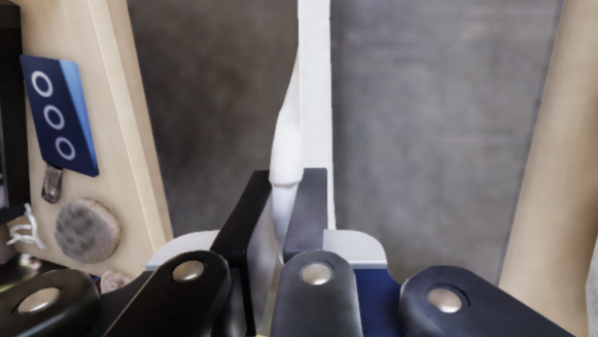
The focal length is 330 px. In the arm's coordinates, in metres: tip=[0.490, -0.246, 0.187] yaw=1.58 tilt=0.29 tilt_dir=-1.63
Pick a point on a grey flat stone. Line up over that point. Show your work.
Grey flat stone: pixel (74, 223)
Where the gripper would land: (364, 118)
Error right in the image ≈ -0.257 m
Error up in the image ≈ -0.114 m
Image right, in the arm's axes = (cos(yaw), sin(yaw)) = (cos(1.58), sin(1.58)) = (-0.009, 1.000)
Image up, in the arm's axes = (-sin(yaw), cos(yaw)) = (-1.000, -0.009)
Move = error right × image right + error up × image up = -0.257 × (-0.009, 1.000) + (-0.114) × (-1.000, -0.009) = (0.116, -0.256) m
New position = tip + move = (0.490, -0.246) + (0.116, -0.256) = (0.606, -0.502) m
Length of the move = √(0.116² + (-0.256)²) = 0.281 m
Already lined up (within 0.02 m)? 0.281 ≥ 0.02, so no
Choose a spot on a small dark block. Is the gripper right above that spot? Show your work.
Small dark block: pixel (53, 198)
Where the gripper would land: (364, 118)
Error right in the image ≈ -0.281 m
Error up in the image ≈ -0.094 m
Image right, in the arm's axes = (cos(yaw), sin(yaw)) = (cos(1.58), sin(1.58)) = (-0.009, 1.000)
Image up, in the arm's axes = (-sin(yaw), cos(yaw)) = (-1.000, -0.009)
Move = error right × image right + error up × image up = -0.281 × (-0.009, 1.000) + (-0.094) × (-1.000, -0.009) = (0.097, -0.280) m
New position = tip + move = (0.490, -0.246) + (0.097, -0.280) = (0.587, -0.526) m
Length of the move = √(0.097² + (-0.280)²) = 0.296 m
Lined up (within 0.02 m)? 0.296 ≥ 0.02, so no
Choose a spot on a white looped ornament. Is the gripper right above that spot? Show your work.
White looped ornament: pixel (28, 208)
Where the gripper would land: (364, 118)
Error right in the image ≈ -0.322 m
Error up in the image ≈ -0.112 m
Image right, in the arm's axes = (cos(yaw), sin(yaw)) = (cos(1.58), sin(1.58)) = (-0.009, 1.000)
Image up, in the arm's axes = (-sin(yaw), cos(yaw)) = (-1.000, -0.009)
Move = error right × image right + error up × image up = -0.322 × (-0.009, 1.000) + (-0.112) × (-1.000, -0.009) = (0.115, -0.321) m
New position = tip + move = (0.490, -0.246) + (0.115, -0.321) = (0.605, -0.567) m
Length of the move = √(0.115² + (-0.321)²) = 0.341 m
Lined up (within 0.02 m)? 0.341 ≥ 0.02, so no
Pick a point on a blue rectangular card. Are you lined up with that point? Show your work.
Blue rectangular card: pixel (74, 132)
Where the gripper would land: (364, 118)
Error right in the image ≈ -0.236 m
Error up in the image ≈ -0.030 m
Image right, in the arm's axes = (cos(yaw), sin(yaw)) = (cos(1.58), sin(1.58)) = (-0.009, 1.000)
Image up, in the arm's axes = (-sin(yaw), cos(yaw)) = (-1.000, -0.009)
Move = error right × image right + error up × image up = -0.236 × (-0.009, 1.000) + (-0.030) × (-1.000, -0.009) = (0.032, -0.236) m
New position = tip + move = (0.490, -0.246) + (0.032, -0.236) = (0.522, -0.482) m
Length of the move = √(0.032² + (-0.236)²) = 0.238 m
Lined up (within 0.02 m)? 0.238 ≥ 0.02, so no
